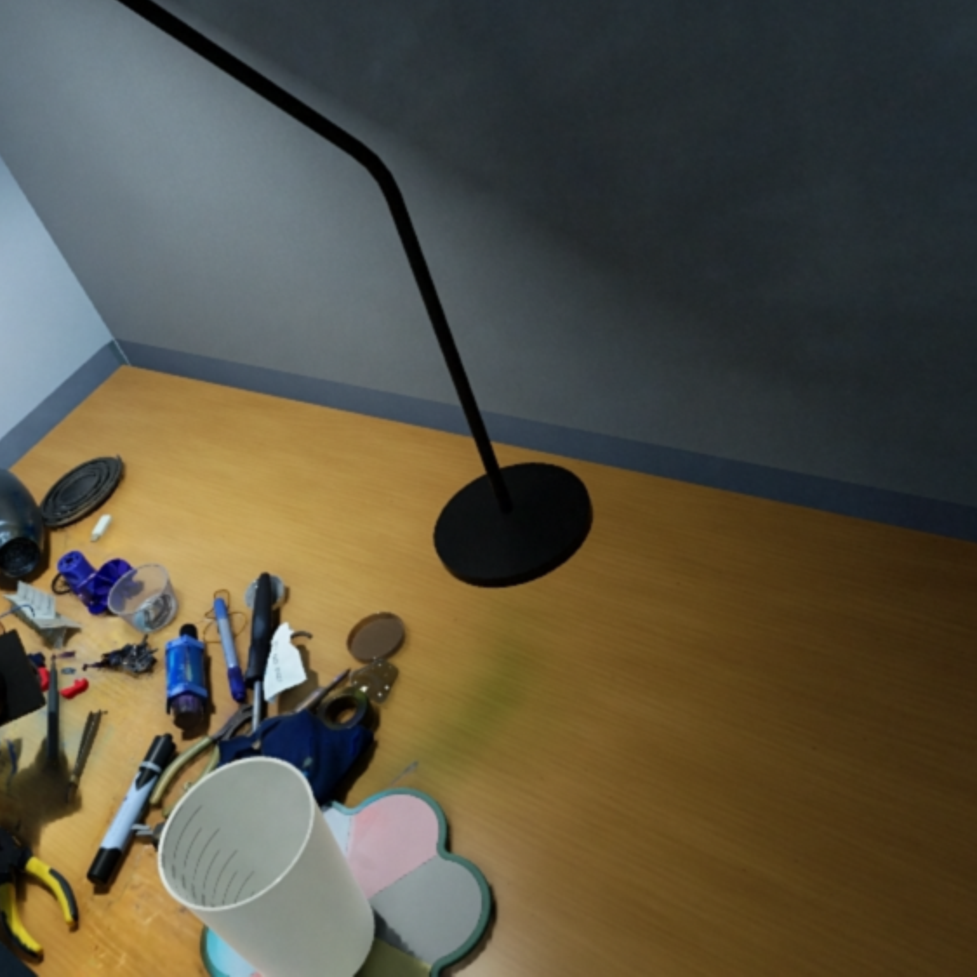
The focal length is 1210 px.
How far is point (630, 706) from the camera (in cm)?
86.4
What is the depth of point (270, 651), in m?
1.037
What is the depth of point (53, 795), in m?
1.033
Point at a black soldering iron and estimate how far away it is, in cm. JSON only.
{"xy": [259, 652], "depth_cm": 103.0}
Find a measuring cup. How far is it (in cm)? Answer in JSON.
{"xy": [303, 918], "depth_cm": 72.6}
